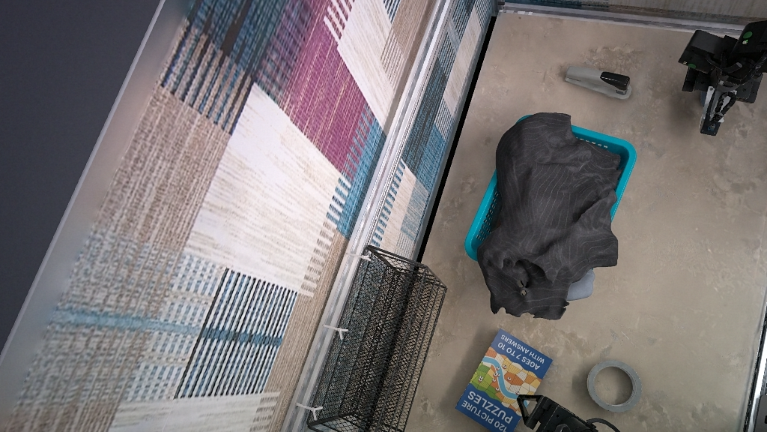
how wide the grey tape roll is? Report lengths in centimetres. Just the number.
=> 10.2
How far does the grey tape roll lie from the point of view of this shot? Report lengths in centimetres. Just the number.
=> 108.4
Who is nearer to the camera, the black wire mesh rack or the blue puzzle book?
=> black wire mesh rack
